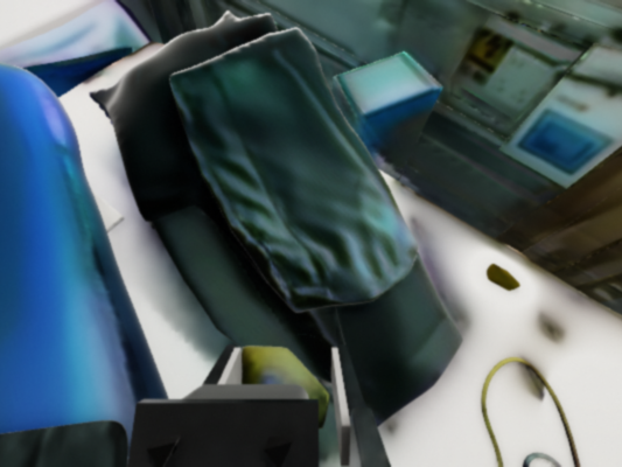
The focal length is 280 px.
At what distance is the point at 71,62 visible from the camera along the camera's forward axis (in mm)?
735

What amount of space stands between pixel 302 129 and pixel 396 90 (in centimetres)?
22.4

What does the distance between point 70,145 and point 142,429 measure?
0.39 metres

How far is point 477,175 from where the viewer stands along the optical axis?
68.0 centimetres

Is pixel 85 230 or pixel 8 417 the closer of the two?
pixel 8 417

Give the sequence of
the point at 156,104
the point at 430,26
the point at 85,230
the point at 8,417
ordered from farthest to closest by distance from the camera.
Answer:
the point at 430,26 > the point at 156,104 > the point at 85,230 > the point at 8,417

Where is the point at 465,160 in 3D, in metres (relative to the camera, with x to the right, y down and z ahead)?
(0.366, -0.173, 0.675)

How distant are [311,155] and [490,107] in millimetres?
468

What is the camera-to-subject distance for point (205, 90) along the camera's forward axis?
27.1 centimetres

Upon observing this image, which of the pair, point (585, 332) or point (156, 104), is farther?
point (585, 332)

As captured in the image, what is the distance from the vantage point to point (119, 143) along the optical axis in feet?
0.91

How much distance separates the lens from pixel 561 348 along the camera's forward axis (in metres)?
0.34

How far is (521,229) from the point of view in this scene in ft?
2.14

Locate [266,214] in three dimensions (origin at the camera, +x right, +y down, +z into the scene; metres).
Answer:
(-0.044, -0.019, 0.283)

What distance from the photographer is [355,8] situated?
1.961ft

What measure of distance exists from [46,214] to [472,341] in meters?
0.47

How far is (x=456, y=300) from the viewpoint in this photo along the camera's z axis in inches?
14.33

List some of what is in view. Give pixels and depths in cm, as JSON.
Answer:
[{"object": "thin curved cable", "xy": [552, 394], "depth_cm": 31.5}, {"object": "small dark olive scrap", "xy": [503, 280], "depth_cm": 36.7}]
